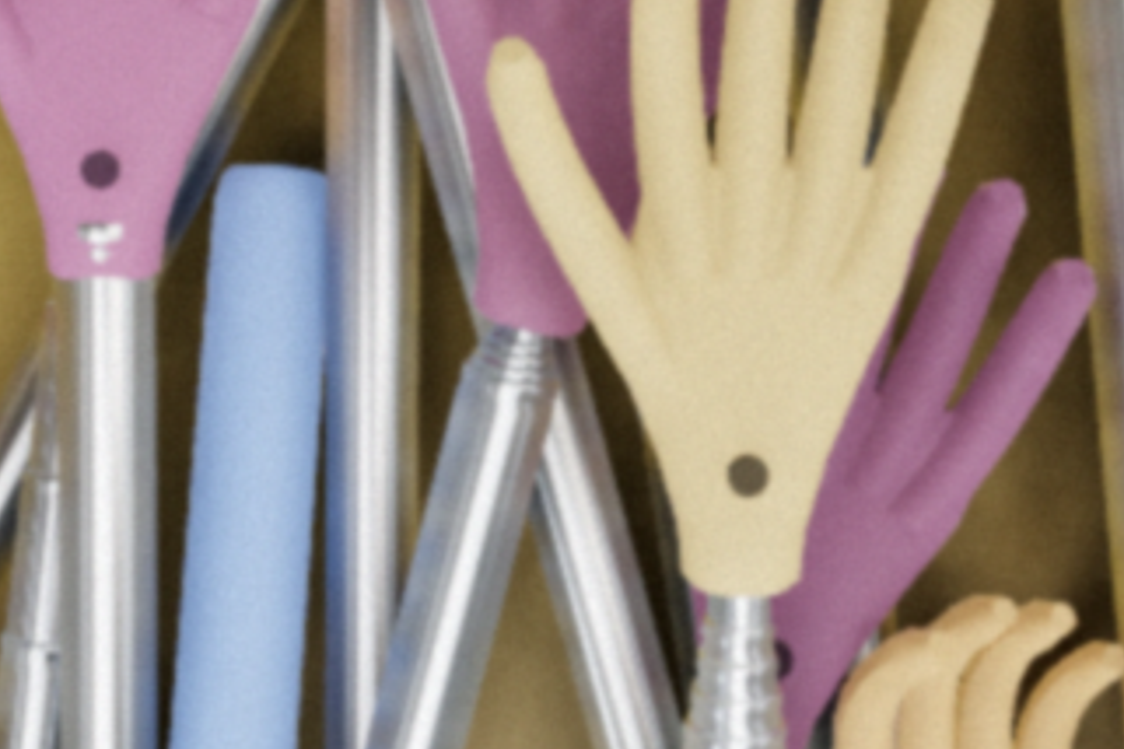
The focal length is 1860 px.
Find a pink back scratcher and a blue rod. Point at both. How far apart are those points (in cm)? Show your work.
Pink back scratcher: pixel (85, 96), depth ≈ 18.1 cm
Blue rod: pixel (274, 428), depth ≈ 19.3 cm
Offset in the image plane ≈ 3.7 cm
Depth offset = 19.3 - 18.1 = 1.2 cm
Straight-line distance = √(offset in the image plane² + depth offset²) = √(3.7² + 1.2²) = 3.9 cm
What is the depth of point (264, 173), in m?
0.196
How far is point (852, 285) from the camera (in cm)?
16.7
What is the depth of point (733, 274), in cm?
16.8
